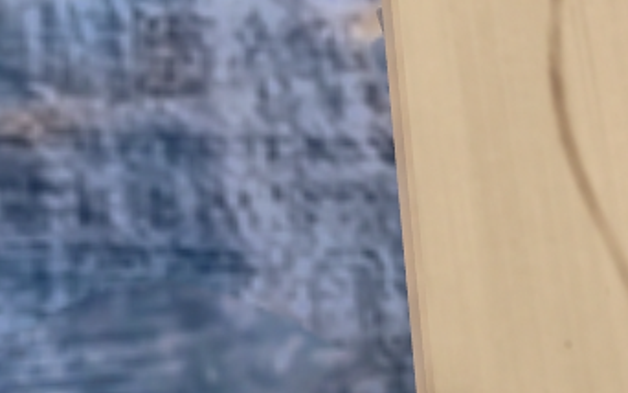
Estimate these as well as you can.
[request] What's the distance from my viewpoint to the point at [524, 171]? A rough figure will do.
[reply] 4 in
[request] depth of the point at [571, 335]
A rough figure will do.
[reply] 4 in
[request] Determine whether the point at [522, 213] is positioned at a distance of less than 1.9 in from the camera.
[reply] No
[request] Depth to the point at [412, 171], please. A rough figure will do.
[reply] 4 in
[request] Can you tell if the point at [599, 213] is more than 9 in away from the camera?
[reply] No
